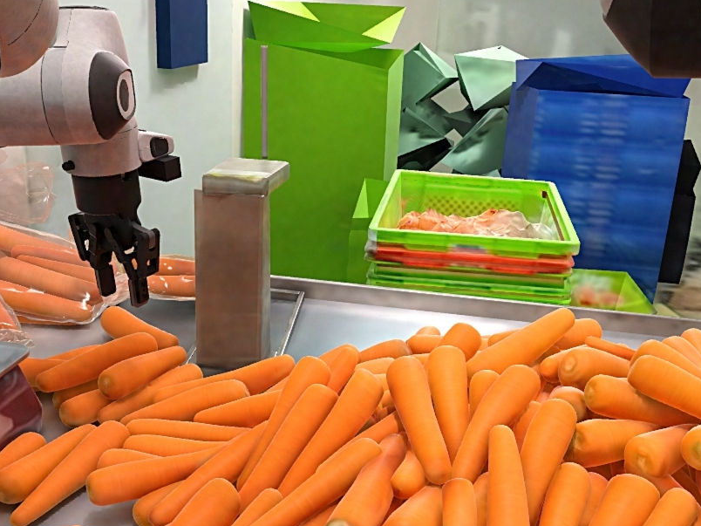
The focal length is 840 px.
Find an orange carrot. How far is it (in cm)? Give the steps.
Pixel: (375, 502)
Opposite edges: (352, 485), (388, 509)
Span in pixels = √((388 - 352)² + (509 - 485)²) = 43 px
Physical span ≈ 4.0 cm
Depth = focal length · physical span / span in pixels = 840 · 4.0 / 43 = 78.1 cm
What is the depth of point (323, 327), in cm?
148.9
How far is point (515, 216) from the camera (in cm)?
187.8
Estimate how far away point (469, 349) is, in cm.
105.2
